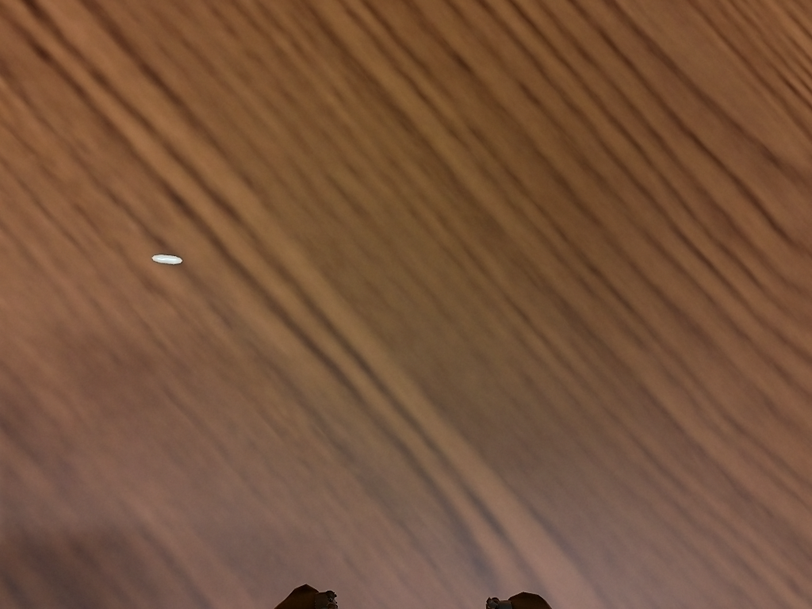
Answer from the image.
Pixel x=554, y=446 lies ahead of the gripper tips, along the gripper axis, by 10.3 cm.
Moving straight along its axis, the tool tip reaches the level of pixel x=232, y=391 after 9.2 cm.
The arm's lateral step to align the jaws with pixel x=676, y=548 is 5.5 cm right.
The approach-axis offset between the TCP and pixel x=676, y=548 is 9.5 cm.
Aligning the TCP with pixel x=554, y=446 requires a shift to the right.
To be in line with pixel x=232, y=391, the fingertips should slide 3.7 cm left.
